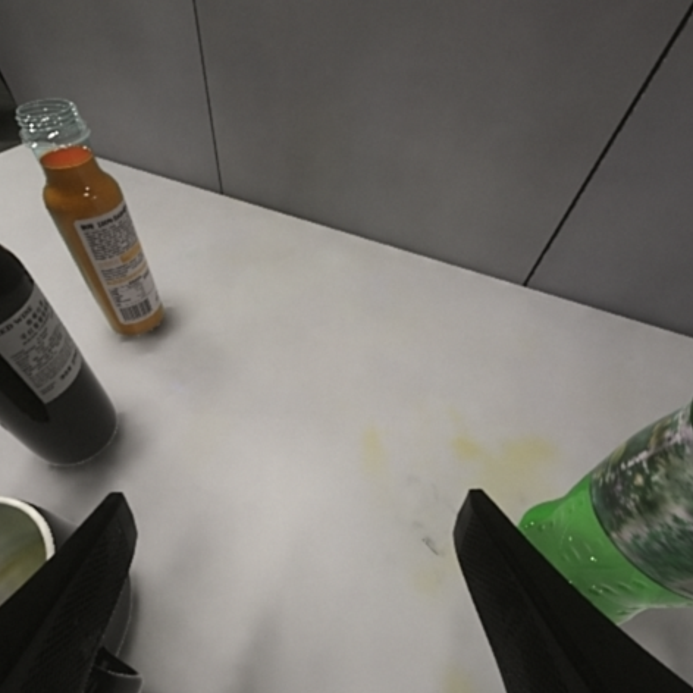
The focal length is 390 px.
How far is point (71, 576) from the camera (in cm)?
8.8
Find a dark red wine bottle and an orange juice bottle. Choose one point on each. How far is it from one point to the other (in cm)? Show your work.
Dark red wine bottle: at (44, 379), depth: about 21.8 cm
Orange juice bottle: at (84, 184), depth: about 26.5 cm
Offset across the image: about 13.0 cm
Depth offset = 26.5 - 21.8 = 4.7 cm
Total distance = sqrt(offset across the image^2 + depth offset^2) = sqrt(13.0^2 + 4.7^2) = 13.8 cm
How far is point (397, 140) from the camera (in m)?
0.383
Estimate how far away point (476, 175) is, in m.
0.369
